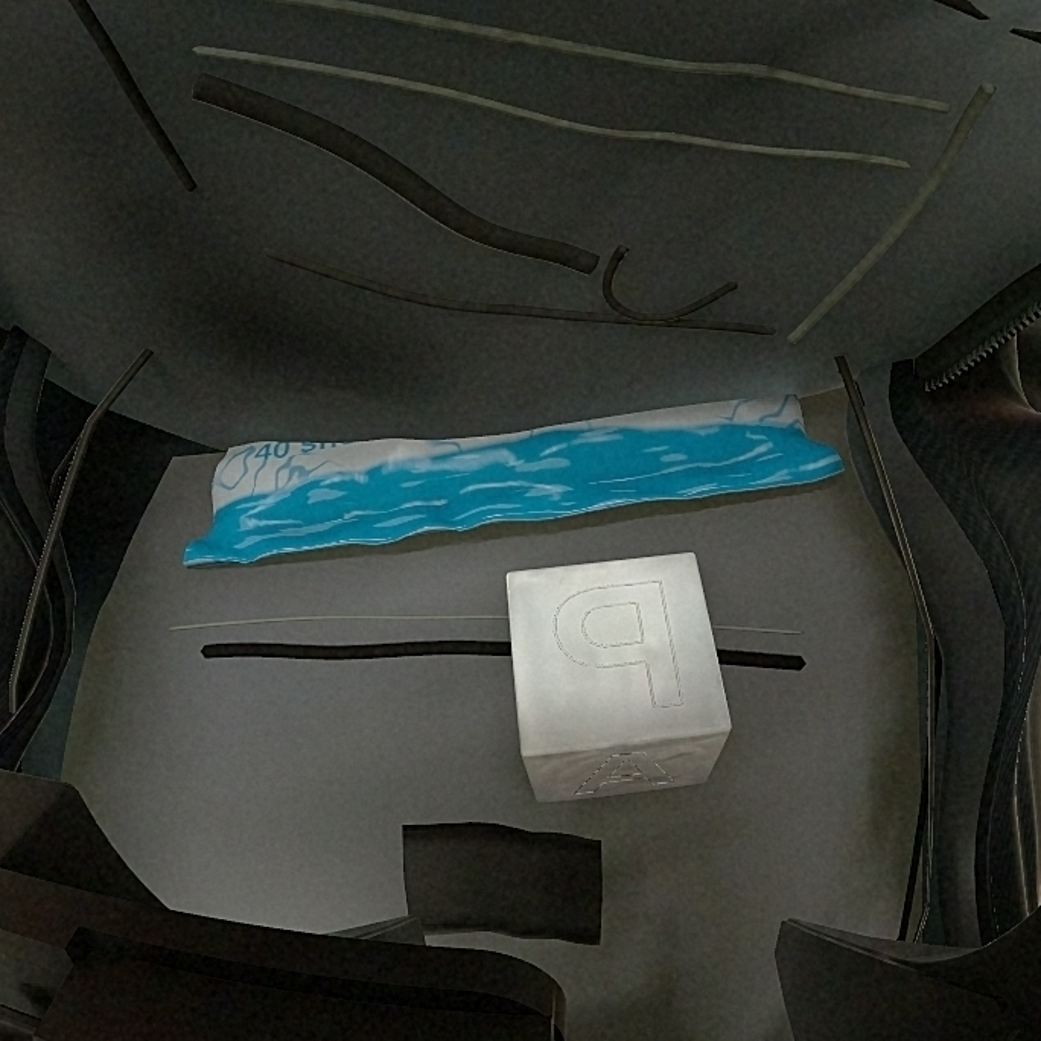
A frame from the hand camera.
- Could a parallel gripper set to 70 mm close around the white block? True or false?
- true
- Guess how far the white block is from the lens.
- Looks like 191 mm.
